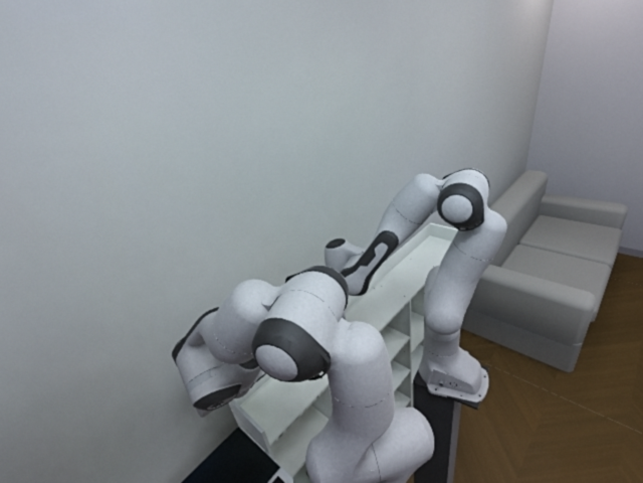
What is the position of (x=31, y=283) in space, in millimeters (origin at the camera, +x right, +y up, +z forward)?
(-617, -89, 709)

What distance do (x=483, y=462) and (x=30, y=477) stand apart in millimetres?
2013

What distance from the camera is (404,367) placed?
69.66 inches

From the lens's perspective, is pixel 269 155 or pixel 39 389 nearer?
pixel 39 389

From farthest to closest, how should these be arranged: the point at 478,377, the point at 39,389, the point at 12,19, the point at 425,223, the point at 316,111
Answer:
the point at 425,223 → the point at 316,111 → the point at 478,377 → the point at 39,389 → the point at 12,19

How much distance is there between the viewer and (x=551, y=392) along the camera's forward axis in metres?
2.12

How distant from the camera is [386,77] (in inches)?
55.48

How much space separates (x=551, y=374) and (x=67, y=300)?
268.8 cm

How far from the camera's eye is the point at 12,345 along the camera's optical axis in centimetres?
71.2

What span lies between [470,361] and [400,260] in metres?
0.75

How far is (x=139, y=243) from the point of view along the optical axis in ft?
2.78

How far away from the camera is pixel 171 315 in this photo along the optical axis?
96.3cm

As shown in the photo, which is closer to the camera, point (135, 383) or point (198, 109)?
point (198, 109)

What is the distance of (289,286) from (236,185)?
556 millimetres

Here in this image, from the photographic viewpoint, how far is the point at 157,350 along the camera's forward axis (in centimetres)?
95.9

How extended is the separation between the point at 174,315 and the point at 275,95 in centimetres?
73.1

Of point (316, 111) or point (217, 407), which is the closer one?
point (217, 407)

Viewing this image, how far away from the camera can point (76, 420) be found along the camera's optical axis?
0.85m

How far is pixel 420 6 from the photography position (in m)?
1.46

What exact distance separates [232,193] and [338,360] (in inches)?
26.34

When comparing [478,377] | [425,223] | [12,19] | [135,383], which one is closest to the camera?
[12,19]

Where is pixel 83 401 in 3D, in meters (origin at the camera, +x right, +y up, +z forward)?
(-0.605, -0.408, 0.847)

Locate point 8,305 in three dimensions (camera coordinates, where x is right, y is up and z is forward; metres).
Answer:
(-0.649, -0.132, 0.691)
